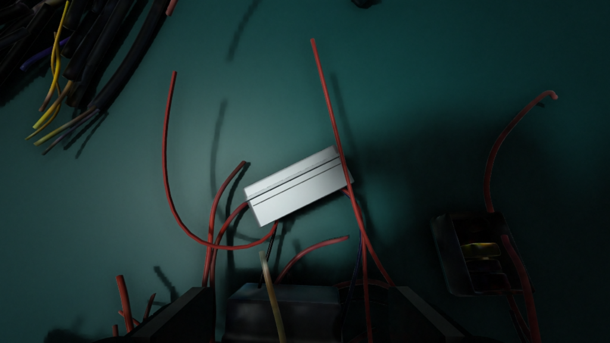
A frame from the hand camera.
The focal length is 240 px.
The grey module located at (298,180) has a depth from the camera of 100 mm.
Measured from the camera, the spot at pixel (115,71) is 128 mm away.
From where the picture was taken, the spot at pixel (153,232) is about 123 mm away.
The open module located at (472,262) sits 104 mm from the camera.
